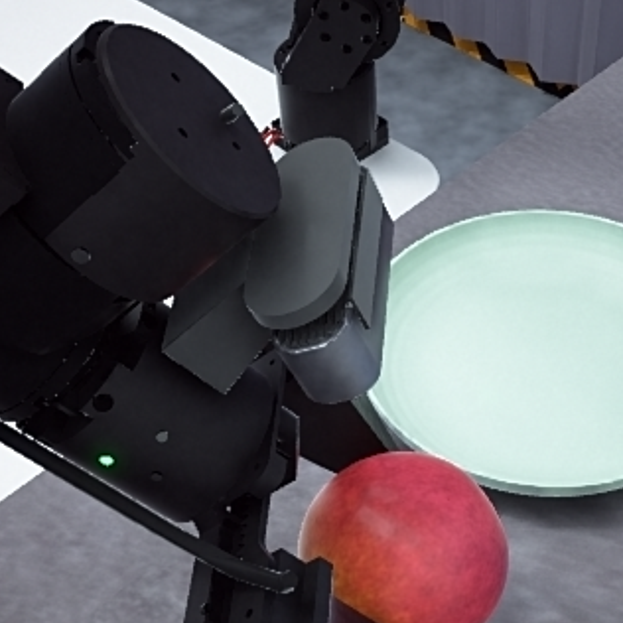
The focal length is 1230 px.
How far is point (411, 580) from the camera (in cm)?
42.0
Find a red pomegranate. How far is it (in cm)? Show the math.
Location: (411, 515)
Opposite edges: (339, 473), (486, 620)
Span in pixels = sqrt((486 - 339)^2 + (620 - 473)^2) = 208 px
True span: about 7.5 cm
Distance from the camera = focal length * true span / span in pixels = 1230 * 7.5 / 208 = 44.4 cm
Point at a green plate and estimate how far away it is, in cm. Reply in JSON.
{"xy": [513, 375], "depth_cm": 65.5}
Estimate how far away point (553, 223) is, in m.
0.71
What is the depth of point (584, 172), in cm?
77.7
